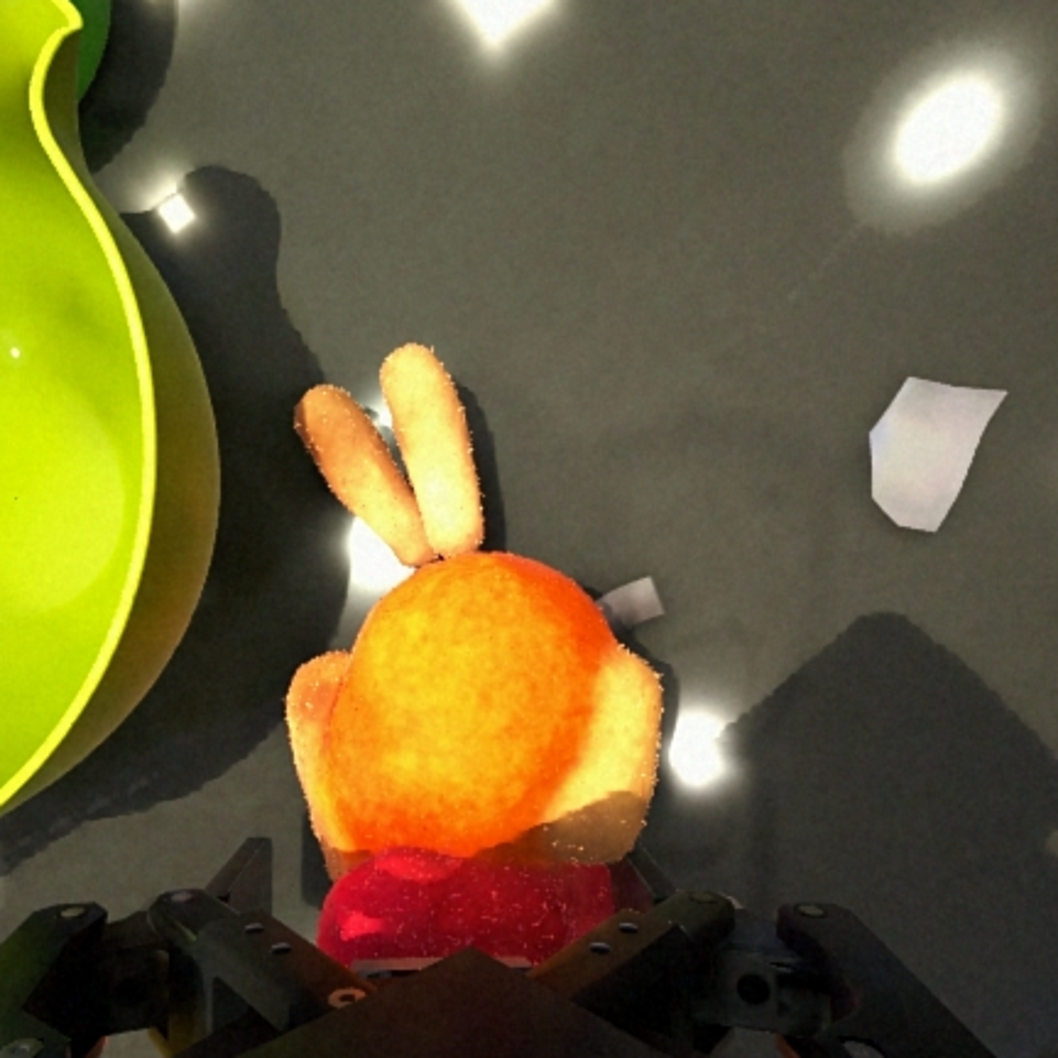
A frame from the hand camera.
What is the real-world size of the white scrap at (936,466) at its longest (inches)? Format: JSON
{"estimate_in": 1.6}
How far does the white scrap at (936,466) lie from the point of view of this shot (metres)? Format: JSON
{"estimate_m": 0.210}
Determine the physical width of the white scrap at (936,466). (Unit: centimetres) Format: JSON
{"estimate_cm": 2.8}
